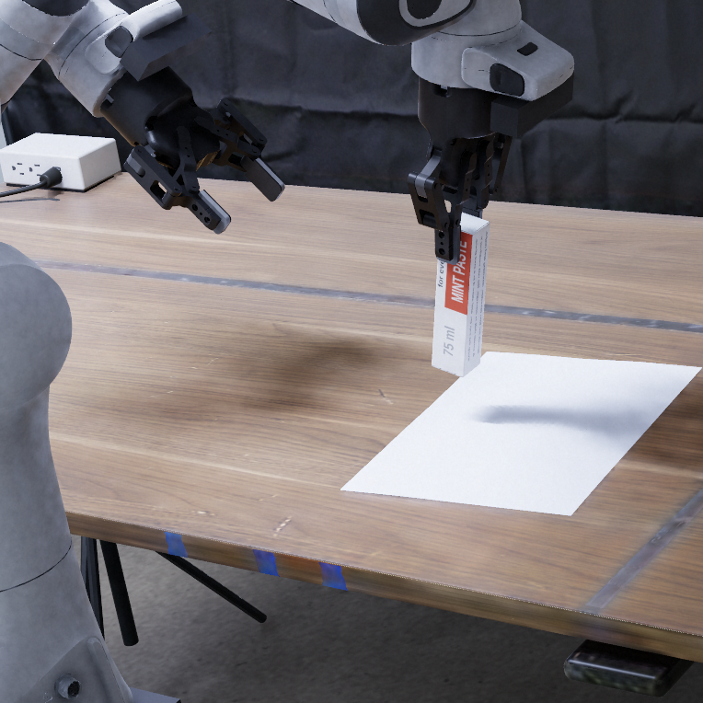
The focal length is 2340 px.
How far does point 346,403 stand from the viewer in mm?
2152

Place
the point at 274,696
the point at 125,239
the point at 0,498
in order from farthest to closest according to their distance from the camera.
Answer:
the point at 274,696 > the point at 125,239 > the point at 0,498

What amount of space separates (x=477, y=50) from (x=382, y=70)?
2.900ft

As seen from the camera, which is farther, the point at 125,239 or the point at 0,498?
the point at 125,239

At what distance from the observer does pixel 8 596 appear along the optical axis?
1583 mm

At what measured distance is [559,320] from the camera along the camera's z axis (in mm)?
2242

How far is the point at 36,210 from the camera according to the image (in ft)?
9.274

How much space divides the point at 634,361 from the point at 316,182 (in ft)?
2.616

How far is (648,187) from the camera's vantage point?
8.417 feet

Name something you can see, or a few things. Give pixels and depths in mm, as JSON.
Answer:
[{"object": "white power socket box", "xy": [42, 171], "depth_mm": 2882}, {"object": "white paper", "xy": [594, 410], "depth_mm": 2043}]

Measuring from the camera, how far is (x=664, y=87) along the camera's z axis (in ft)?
8.272

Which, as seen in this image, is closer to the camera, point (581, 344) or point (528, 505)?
point (528, 505)

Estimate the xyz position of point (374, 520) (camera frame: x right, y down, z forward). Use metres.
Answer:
(0.019, 0.139, 1.929)

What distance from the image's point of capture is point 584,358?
84.72 inches

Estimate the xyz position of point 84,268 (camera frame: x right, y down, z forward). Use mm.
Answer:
(-298, -93, 2608)

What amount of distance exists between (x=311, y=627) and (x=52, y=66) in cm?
159.7

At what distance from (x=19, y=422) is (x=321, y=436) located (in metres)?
0.602

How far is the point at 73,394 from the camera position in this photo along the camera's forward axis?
2.283m
